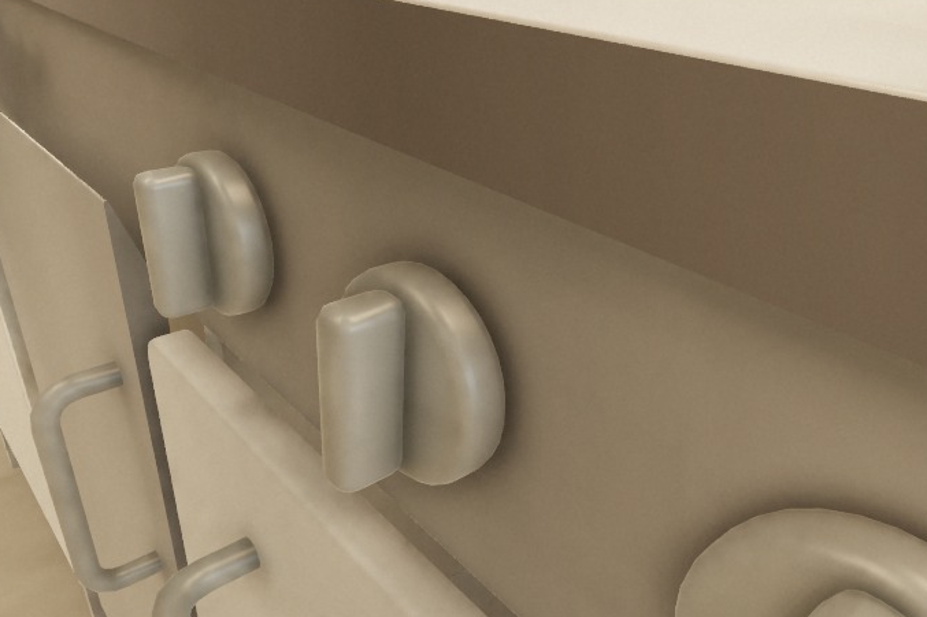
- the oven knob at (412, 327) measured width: 1 inch.
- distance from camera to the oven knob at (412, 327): 4 inches.
